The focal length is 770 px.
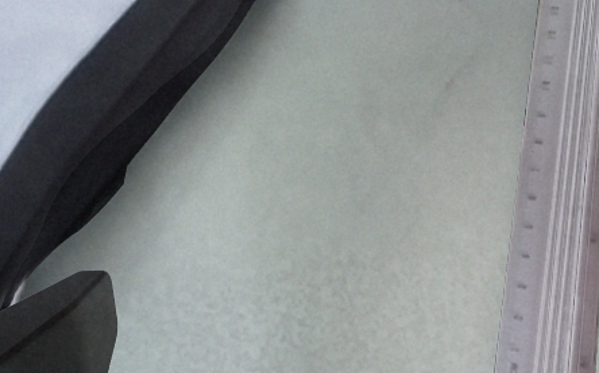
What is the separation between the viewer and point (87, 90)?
0.756ft

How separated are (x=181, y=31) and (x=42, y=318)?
16.7cm

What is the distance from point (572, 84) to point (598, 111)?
0.042ft

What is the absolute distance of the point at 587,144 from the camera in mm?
253

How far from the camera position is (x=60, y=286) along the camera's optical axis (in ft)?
0.341

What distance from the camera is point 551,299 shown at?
238 millimetres

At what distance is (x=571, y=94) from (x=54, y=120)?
0.167 metres

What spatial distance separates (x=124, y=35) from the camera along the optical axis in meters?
0.235

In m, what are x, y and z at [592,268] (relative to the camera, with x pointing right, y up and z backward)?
(0.093, -0.026, -0.240)

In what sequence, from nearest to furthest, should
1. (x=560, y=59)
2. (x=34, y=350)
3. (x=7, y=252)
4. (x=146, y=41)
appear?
(x=34, y=350) < (x=7, y=252) < (x=146, y=41) < (x=560, y=59)

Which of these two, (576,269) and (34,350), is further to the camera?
(576,269)

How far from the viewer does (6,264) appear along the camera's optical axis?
0.723ft

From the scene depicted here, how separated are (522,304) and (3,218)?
155mm

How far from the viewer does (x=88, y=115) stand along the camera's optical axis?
0.233 m

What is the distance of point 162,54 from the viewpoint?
24.4 centimetres

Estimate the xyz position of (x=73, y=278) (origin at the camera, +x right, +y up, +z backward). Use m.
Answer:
(-0.031, -0.012, -0.107)

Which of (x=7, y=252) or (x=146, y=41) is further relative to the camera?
(x=146, y=41)
